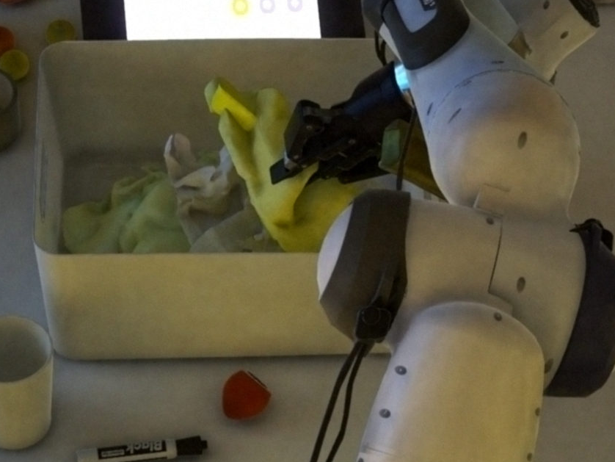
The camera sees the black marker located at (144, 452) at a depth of 2.12 m.
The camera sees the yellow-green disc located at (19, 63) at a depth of 2.46 m.
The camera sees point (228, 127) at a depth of 2.17 m.
